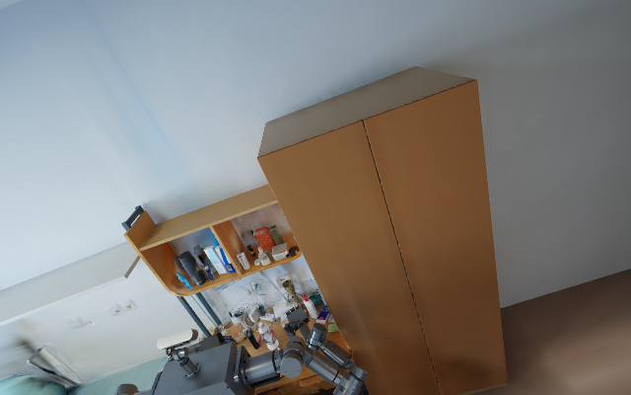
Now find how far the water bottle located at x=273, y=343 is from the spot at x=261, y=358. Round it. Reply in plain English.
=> My estimate is 0.7 m.
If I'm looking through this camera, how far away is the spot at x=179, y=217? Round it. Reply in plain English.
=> It's 1.8 m away.
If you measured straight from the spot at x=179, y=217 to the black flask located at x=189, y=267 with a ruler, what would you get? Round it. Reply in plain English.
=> 0.3 m or so.
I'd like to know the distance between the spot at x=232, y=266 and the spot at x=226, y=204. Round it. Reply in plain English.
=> approx 0.4 m
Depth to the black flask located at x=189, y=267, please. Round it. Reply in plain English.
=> It's roughly 1.8 m from the lens.
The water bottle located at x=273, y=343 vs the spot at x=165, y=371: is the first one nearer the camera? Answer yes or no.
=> no
